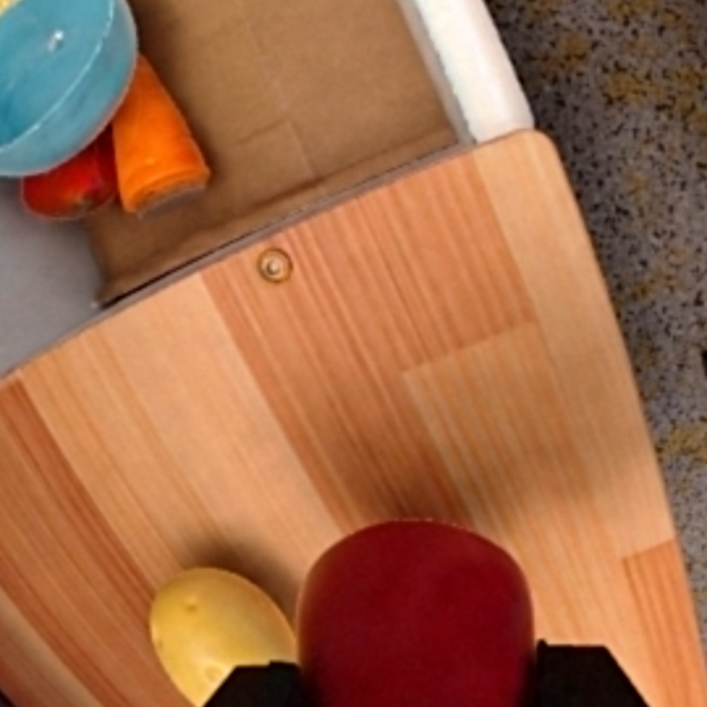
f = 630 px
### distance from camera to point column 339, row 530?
Around 15 cm

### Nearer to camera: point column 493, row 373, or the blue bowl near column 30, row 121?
Point column 493, row 373

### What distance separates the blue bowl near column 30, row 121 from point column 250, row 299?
Around 13 cm

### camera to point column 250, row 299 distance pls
Around 13 cm

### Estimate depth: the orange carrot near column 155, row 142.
Around 19 cm

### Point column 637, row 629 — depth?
Around 15 cm

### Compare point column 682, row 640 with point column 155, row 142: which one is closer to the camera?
Point column 682, row 640

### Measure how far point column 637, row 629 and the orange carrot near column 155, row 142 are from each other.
Around 21 cm

